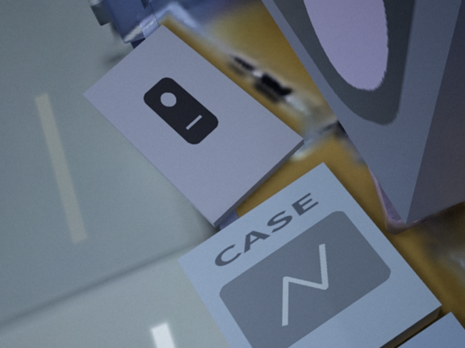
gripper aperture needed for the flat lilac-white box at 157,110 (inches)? About 4.0 inches.
